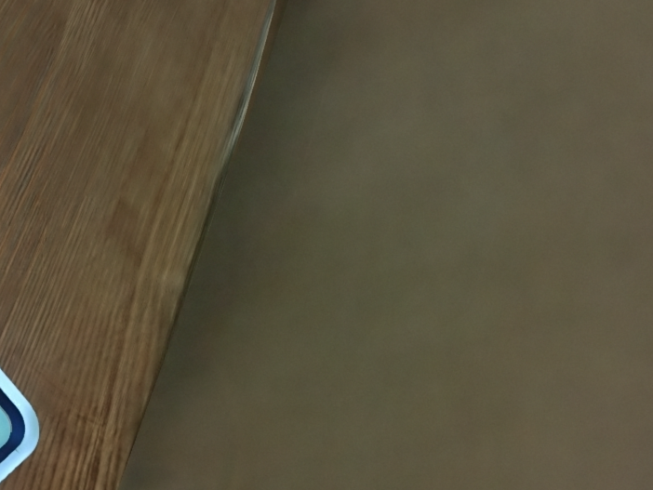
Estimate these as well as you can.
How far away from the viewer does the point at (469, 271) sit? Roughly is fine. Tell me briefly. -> Estimated at 23 inches.
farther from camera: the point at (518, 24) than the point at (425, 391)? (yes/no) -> yes
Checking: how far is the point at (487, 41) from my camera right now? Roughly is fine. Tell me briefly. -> It's about 28 inches away.
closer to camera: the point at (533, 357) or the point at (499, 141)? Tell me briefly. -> Pretty sure it's the point at (533, 357).
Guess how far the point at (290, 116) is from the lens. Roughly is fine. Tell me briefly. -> The camera is 31 inches from the point at (290, 116).
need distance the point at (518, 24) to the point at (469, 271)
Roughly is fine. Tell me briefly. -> 9 inches
